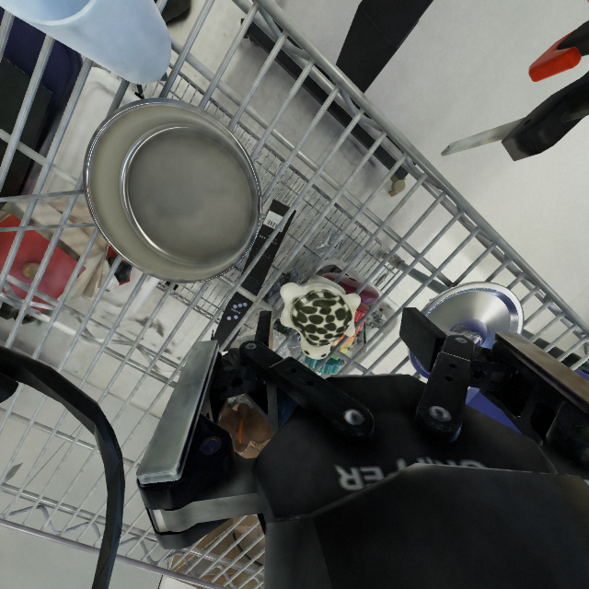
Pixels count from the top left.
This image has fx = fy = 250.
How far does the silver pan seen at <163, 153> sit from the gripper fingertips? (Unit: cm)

15.0 centimetres

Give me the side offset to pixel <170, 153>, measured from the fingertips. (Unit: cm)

left by 10.4 centimetres

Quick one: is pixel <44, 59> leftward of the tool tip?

yes

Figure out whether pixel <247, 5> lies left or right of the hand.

left

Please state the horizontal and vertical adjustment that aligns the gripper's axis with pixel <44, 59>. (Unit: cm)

left by 16.6 centimetres; up by 14.7 centimetres

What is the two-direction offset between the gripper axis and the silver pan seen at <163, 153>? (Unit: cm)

left by 10.8 centimetres; up by 10.1 centimetres

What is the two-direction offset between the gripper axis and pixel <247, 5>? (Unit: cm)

left by 5.4 centimetres; up by 18.2 centimetres

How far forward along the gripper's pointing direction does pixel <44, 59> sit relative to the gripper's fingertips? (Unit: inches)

1.2 inches

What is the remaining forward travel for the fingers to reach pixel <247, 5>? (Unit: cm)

5.2 centimetres

